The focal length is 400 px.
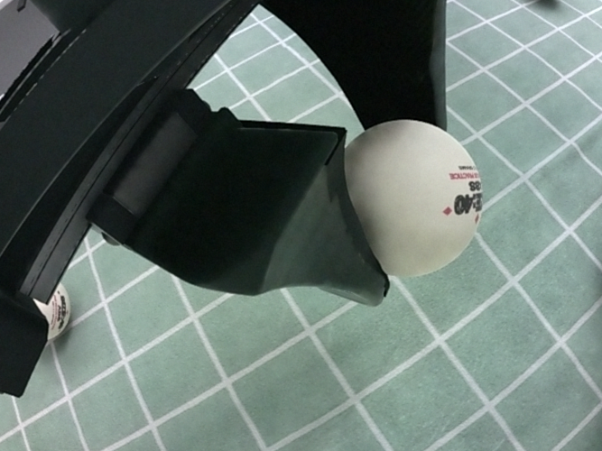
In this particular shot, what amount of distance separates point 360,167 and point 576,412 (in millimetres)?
162

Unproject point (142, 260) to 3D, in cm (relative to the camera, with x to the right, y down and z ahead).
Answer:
(-9.4, 2.0, 22.5)

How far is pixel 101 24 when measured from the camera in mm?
30

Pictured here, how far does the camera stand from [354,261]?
0.256ft

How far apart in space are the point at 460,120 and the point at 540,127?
5.3 cm

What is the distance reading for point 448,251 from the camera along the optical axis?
0.087m

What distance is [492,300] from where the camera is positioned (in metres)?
0.177

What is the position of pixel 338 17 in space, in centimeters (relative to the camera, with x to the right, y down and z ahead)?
(0.9, -5.1, 8.9)

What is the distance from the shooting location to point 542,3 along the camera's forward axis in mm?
271

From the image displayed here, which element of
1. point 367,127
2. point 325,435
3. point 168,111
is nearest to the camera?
point 168,111

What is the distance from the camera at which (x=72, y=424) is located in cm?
18.6

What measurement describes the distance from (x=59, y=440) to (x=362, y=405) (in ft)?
0.575

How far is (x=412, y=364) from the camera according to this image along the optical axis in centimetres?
17.2

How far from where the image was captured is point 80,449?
0.178 metres

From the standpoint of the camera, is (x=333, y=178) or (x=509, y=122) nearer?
(x=333, y=178)

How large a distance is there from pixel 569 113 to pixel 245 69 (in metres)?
0.230

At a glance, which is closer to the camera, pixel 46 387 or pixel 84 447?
pixel 84 447

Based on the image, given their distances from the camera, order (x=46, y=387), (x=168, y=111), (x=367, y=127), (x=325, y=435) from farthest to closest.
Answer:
1. (x=46, y=387)
2. (x=325, y=435)
3. (x=367, y=127)
4. (x=168, y=111)

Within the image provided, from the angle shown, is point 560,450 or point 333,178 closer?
point 333,178

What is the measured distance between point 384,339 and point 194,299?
10.0 centimetres

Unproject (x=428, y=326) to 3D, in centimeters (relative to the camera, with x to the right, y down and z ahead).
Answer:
(5.9, 4.8, 17.8)

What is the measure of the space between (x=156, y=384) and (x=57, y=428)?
78 mm

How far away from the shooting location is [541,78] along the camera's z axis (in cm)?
23.3
